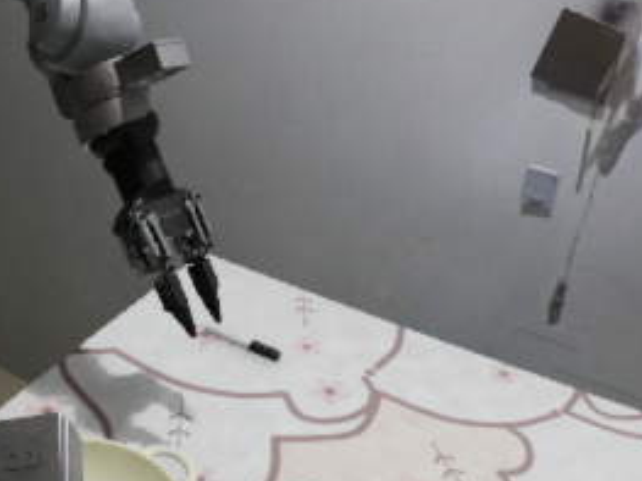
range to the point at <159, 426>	73.0 centimetres
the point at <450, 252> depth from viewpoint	119.9 centimetres
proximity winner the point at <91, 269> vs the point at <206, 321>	The point at <206, 321>
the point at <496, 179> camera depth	111.9 centimetres
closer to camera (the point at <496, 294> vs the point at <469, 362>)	The point at <469, 362>
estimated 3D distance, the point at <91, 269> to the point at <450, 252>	78.9 centimetres
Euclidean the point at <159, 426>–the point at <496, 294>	65.1 centimetres
